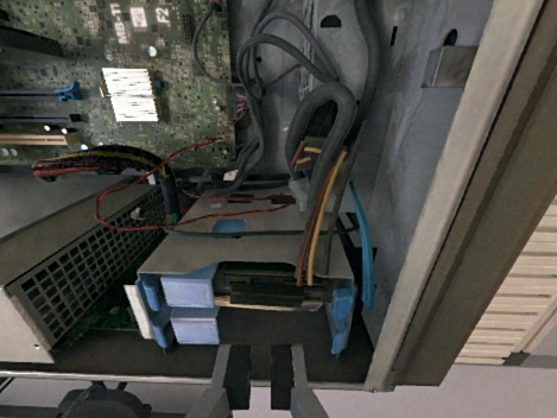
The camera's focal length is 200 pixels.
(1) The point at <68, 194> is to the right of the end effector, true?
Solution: nope
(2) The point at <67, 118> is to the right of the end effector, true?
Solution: nope
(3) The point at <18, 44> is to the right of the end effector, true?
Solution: nope
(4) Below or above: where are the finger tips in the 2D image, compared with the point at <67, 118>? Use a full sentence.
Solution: In the 2D image, the finger tips are below the point at <67, 118>.
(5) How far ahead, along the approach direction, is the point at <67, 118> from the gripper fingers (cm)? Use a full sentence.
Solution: Measured along the approach axis, the fingertips are short of the point at <67, 118> by 15.4 cm.
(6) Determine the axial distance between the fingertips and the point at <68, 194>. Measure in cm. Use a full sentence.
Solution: The gripper's remaining advance to be level with the point at <68, 194> is 11.4 cm.
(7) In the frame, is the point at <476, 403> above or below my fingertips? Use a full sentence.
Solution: In the frame, the point at <476, 403> is below the fingertips.
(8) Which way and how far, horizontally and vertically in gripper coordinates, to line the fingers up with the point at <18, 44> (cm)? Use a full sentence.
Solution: To center the point at <18, 44> on the tool axis, the gripper moves 16.3 cm left and 14.7 cm up.
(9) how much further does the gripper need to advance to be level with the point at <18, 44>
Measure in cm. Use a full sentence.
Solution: The gripper's remaining advance to be level with the point at <18, 44> is 10.0 cm.
